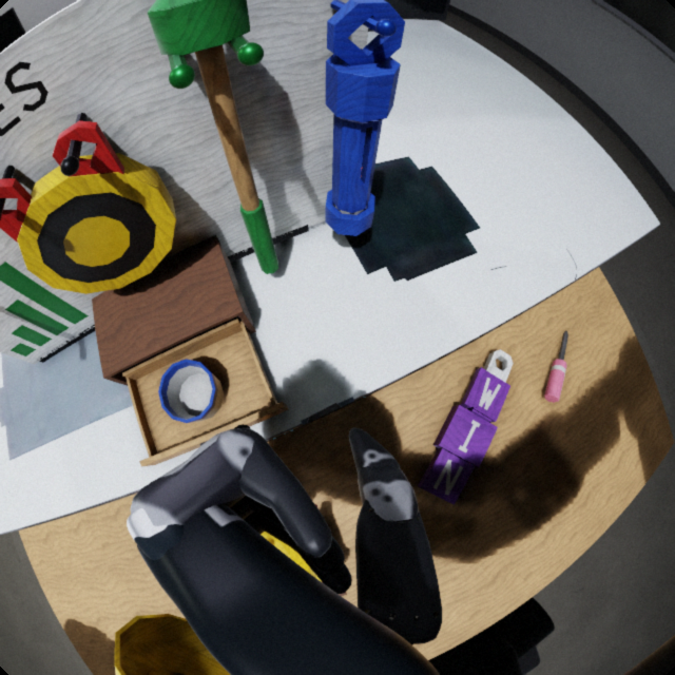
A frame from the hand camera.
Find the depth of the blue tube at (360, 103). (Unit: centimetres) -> 13.5
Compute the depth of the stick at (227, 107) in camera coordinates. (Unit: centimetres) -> 11.6
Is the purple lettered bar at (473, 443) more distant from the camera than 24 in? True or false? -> False
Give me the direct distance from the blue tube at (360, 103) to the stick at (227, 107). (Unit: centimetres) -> 6.6
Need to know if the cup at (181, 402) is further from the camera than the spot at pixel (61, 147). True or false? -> True
